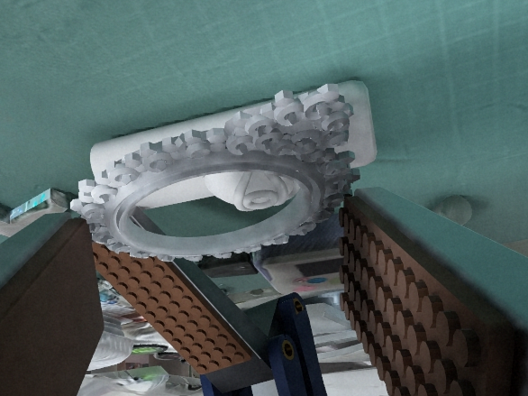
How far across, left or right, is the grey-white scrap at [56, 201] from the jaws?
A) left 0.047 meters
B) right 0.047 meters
A) left 0.047 meters
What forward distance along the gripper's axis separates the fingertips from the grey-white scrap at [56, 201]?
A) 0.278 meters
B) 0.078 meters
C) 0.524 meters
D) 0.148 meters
B) 0.078 meters
